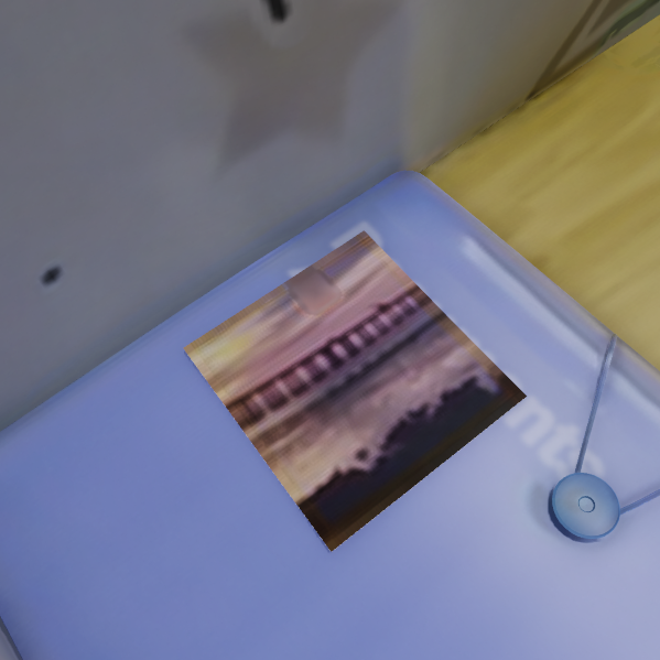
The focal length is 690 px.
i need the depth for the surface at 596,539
9.7 inches.
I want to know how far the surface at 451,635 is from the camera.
9.2 inches.
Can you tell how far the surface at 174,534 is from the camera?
10.0 inches.
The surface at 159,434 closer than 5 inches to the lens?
Nope.
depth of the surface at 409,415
10.7 inches.
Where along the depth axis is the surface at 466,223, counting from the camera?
12.5 inches.
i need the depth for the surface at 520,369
11.0 inches.
